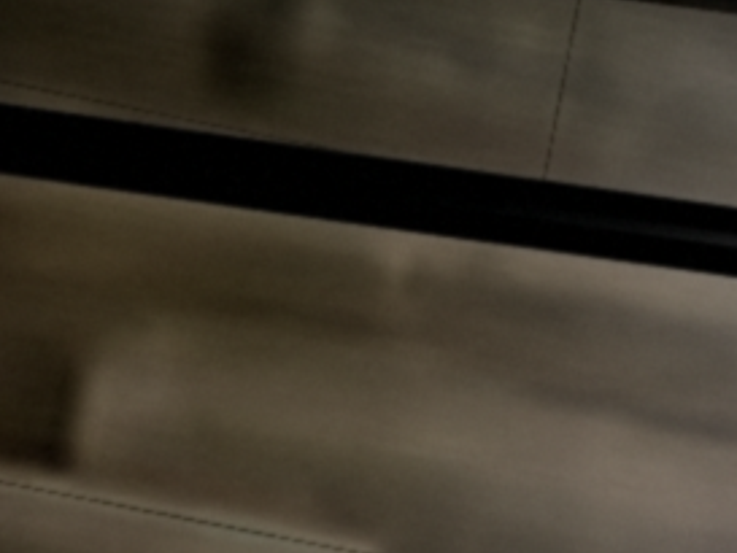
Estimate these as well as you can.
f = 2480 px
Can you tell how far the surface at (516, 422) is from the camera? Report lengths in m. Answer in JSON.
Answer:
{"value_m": 1.269}
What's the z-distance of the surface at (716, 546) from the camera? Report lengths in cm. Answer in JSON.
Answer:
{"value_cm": 127.5}
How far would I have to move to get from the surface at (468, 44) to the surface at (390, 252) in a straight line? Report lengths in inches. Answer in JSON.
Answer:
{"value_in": 4.5}
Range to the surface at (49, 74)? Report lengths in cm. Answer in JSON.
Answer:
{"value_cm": 125.6}
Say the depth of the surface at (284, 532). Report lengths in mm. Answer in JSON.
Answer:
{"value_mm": 1253}
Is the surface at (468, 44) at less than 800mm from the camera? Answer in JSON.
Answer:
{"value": false}
